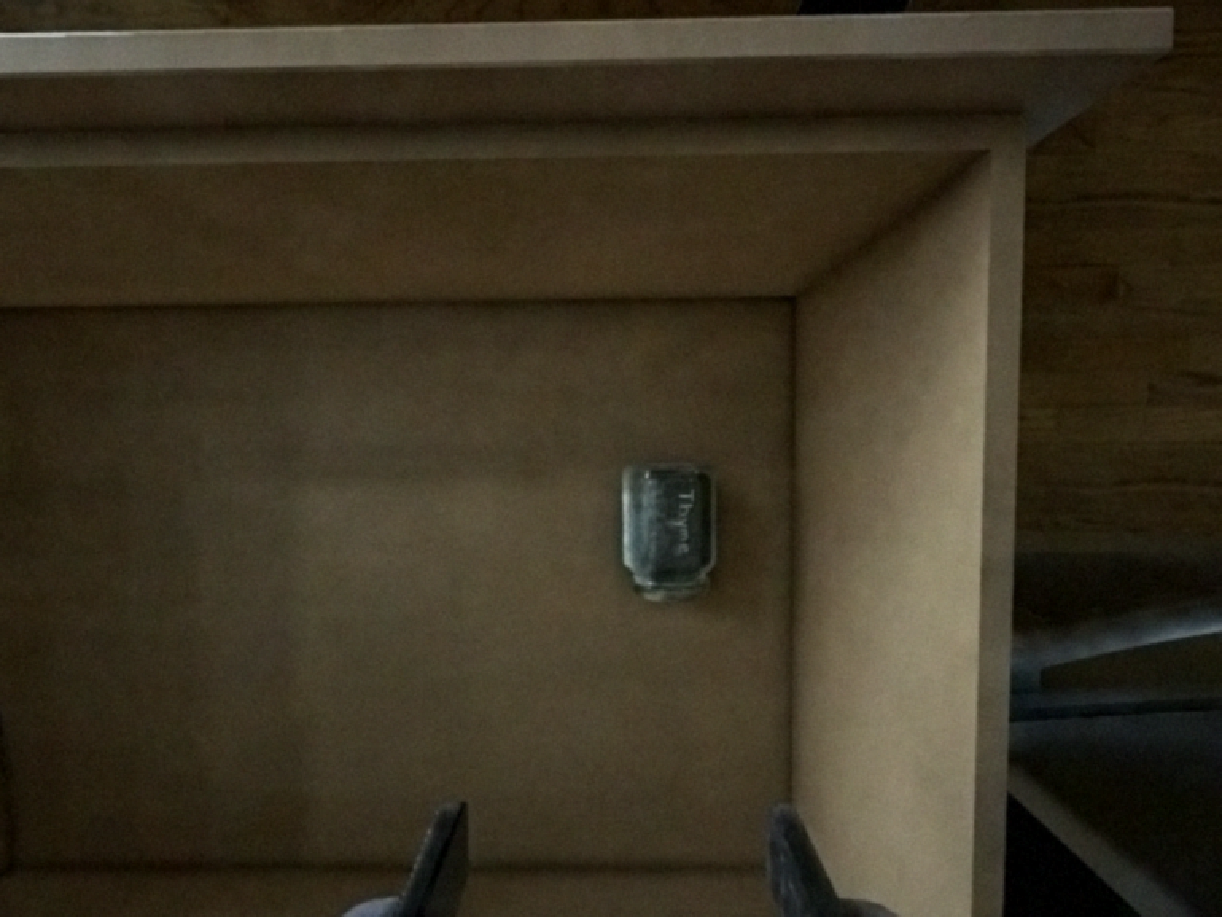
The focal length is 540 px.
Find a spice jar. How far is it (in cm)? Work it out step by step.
Position in the image: (684, 499)
Opposite edges: (669, 463), (669, 589)
Apparent span = 589 - 463 = 126 px
True span ≈ 8.5 cm
Depth = focal length · true span / apparent span = 540 · 8.5 / 126 = 36.4 cm
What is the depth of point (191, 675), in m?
0.426
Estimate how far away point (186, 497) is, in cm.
41.8
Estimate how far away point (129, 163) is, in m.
0.196
